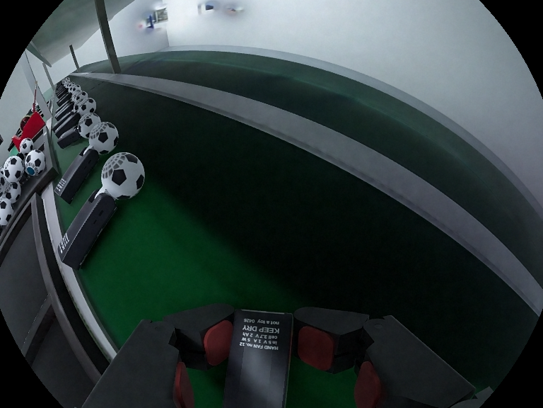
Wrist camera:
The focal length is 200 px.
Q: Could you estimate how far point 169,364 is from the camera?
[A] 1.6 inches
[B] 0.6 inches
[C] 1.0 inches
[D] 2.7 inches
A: [D] 2.7 inches
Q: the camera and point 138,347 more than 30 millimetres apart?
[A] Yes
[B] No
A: [A] Yes
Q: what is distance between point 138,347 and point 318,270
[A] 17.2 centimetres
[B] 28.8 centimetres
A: [A] 17.2 centimetres
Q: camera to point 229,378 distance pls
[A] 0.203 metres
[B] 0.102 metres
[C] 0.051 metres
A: [B] 0.102 metres
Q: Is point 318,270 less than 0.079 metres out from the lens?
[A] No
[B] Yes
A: [A] No
